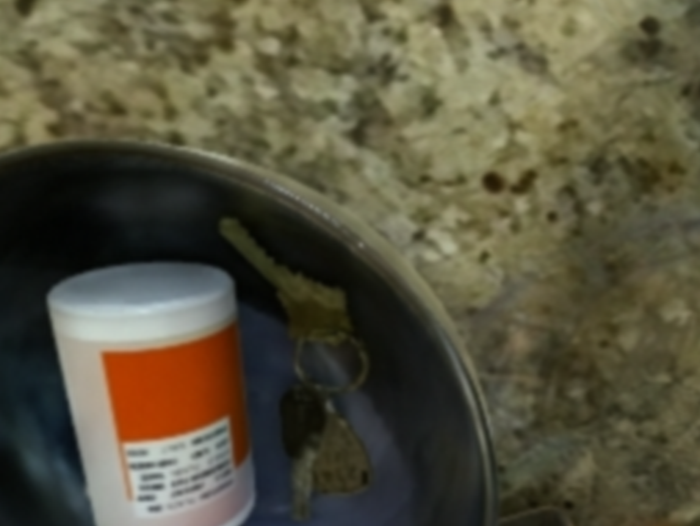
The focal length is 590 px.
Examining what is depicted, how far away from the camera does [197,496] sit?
0.188 m

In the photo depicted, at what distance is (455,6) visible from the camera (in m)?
0.181

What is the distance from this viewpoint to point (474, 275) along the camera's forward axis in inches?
7.82

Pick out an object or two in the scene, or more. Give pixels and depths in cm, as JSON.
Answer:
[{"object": "keys", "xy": [325, 441], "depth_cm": 21.7}]

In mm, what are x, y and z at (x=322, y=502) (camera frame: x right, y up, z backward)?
(-6, -96, -230)

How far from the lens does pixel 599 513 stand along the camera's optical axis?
8.08 inches

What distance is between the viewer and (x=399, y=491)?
0.213m

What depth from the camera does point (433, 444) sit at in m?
0.200

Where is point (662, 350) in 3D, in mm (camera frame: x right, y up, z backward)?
(111, -31, -184)

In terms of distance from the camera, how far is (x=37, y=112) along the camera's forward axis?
23.3 centimetres

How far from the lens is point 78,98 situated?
0.227 m
